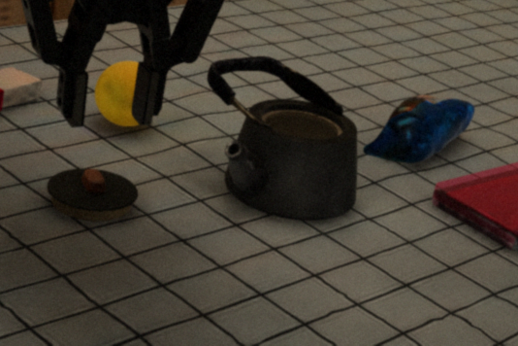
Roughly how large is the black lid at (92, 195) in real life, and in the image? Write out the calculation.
True size ≈ 5.8 cm
Endpoints: (50, 195), (137, 195)
Size in the image = 137 − 50 = 87 px
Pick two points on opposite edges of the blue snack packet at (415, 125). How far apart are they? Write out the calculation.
True size ≈ 5.0 cm
Endpoints: (399, 105), (438, 152)
Size in the image = √((438 − 399)² + (152 − 105)²) = 61 px
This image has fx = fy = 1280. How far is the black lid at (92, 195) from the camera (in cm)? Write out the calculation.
Distance from the camera = focal length × true size ÷ size in the image = 1280 × 5.8 ÷ 87 = 85.3 cm
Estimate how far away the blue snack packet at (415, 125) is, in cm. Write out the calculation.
Distance from the camera = focal length × true size ÷ size in the image = 1280 × 5.0 ÷ 61 = 104.9 cm
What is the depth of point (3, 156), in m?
0.90
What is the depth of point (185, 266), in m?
0.80
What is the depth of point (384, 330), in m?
0.77
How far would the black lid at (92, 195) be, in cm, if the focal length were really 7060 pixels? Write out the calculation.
Distance from the camera = focal length × true size ÷ size in the image = 7060 × 5.8 ÷ 87 = 470.7 cm
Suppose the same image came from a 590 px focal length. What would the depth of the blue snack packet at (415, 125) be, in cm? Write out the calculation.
Distance from the camera = focal length × true size ÷ size in the image = 590 × 5.0 ÷ 61 = 48.4 cm
